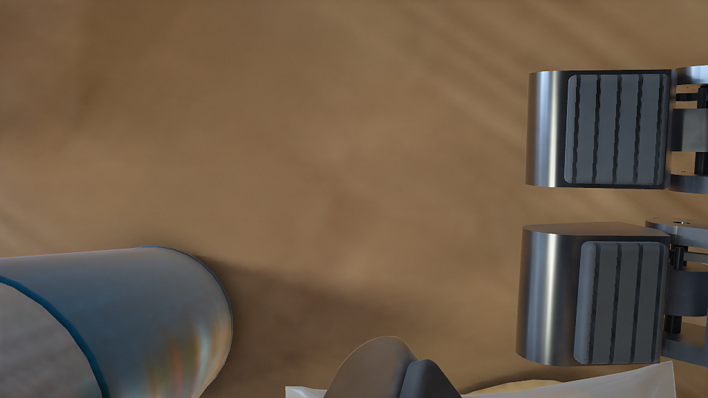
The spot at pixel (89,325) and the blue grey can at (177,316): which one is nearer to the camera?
the spot at pixel (89,325)

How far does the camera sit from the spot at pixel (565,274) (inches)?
4.1 in

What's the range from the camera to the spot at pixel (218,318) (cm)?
15.6 cm

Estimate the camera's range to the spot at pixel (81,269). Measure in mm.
103 mm

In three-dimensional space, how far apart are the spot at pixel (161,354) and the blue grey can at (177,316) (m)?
0.017 m

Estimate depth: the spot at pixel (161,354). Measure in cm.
10.5 cm

